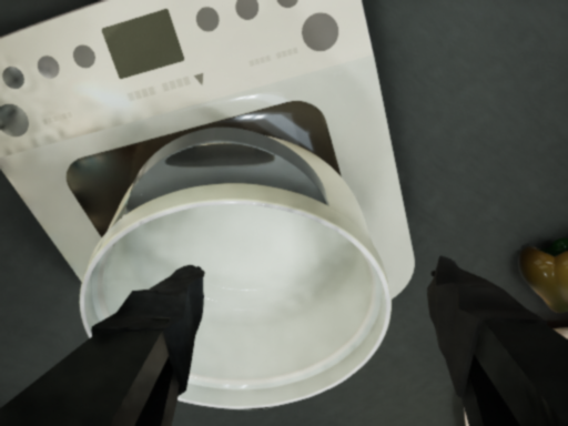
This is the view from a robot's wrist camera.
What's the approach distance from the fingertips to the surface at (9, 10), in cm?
13.2 cm
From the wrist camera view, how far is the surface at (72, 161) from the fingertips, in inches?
5.5 in
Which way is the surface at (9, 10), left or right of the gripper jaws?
left
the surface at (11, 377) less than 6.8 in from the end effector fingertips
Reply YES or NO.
NO
